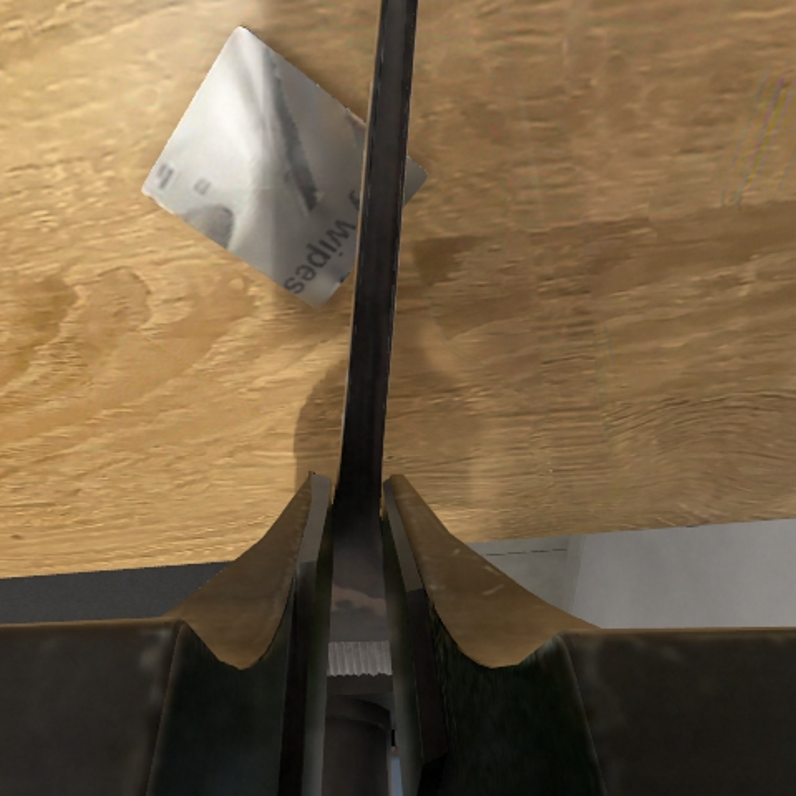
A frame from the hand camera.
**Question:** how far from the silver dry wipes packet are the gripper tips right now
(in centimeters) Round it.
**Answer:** ~8 centimetres

